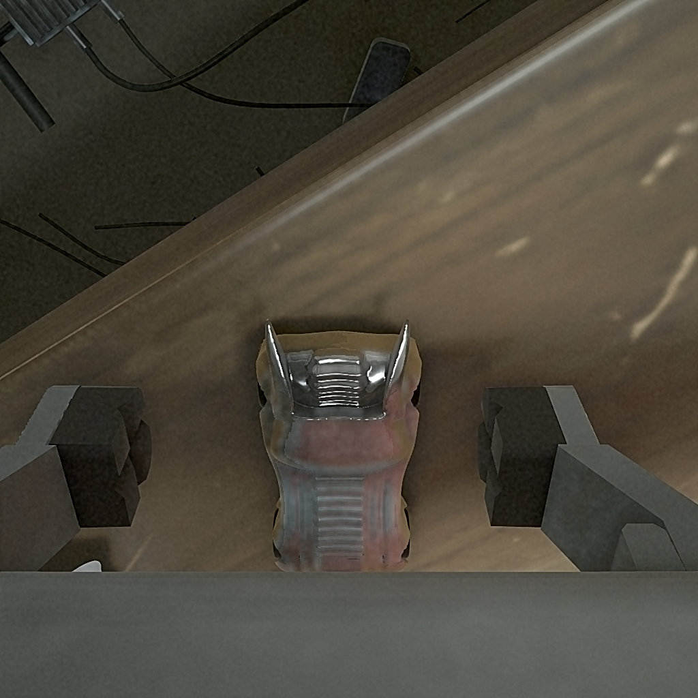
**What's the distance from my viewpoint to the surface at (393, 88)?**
93.2cm

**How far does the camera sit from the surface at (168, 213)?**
106.0cm

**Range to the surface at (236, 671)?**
6.8cm

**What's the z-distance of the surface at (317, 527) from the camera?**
15.1cm

